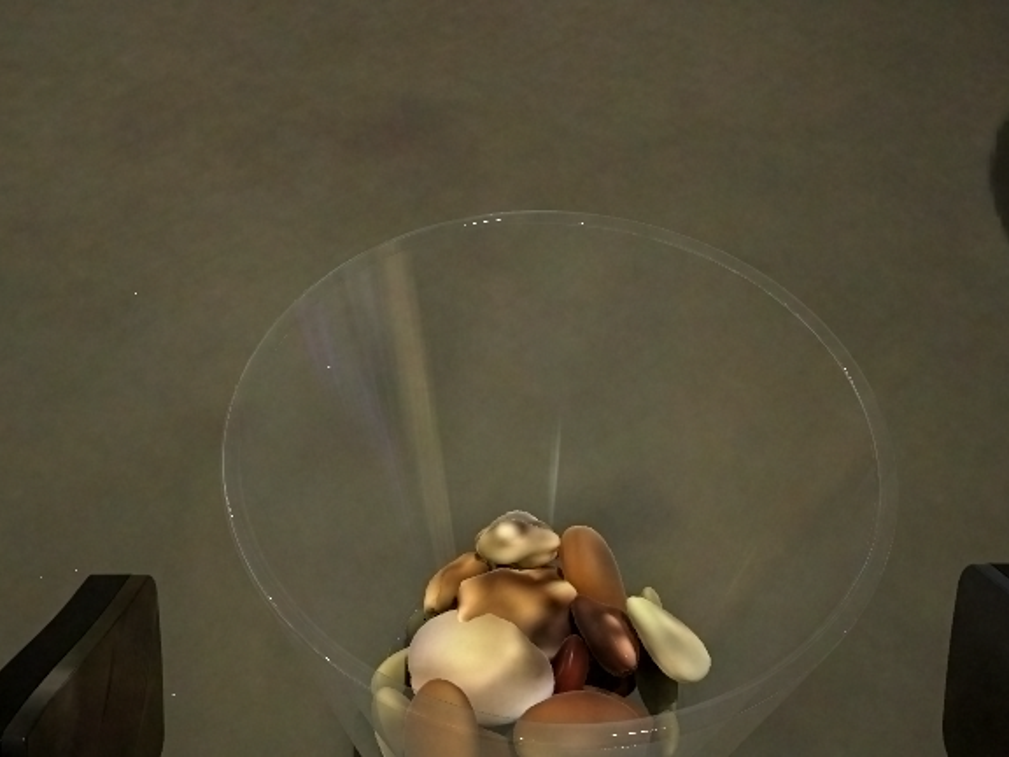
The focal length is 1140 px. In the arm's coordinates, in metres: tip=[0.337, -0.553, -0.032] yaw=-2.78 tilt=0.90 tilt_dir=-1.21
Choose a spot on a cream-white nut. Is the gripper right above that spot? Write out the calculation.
Cream-white nut: at (508, 684)
Going straight down, the gripper lands at: (540, 718)
Gap right in the image ~ -0.004 m
Gap up in the image ~ 0.007 m
Image right, in the arm's axes = (cos(yaw), sin(yaw)) = (cos(-2.78), sin(-2.78)) = (-0.935, -0.354)
Image up, in the arm's axes = (-sin(yaw), cos(yaw)) = (0.354, -0.935)
Move = gap right * image right + gap up * image up = -0.004 * (-0.935, -0.354) + 0.007 * (0.354, -0.935) = (0.006, -0.005) m
New position = tip + move = (0.337, -0.553) + (0.006, -0.005) = (0.343, -0.558) m
Length of the move = sqrt(0.006**2 + (-0.005)**2) = 0.008 m
Lined up (within 0.02 m)? 0.008 < 0.02, so yes
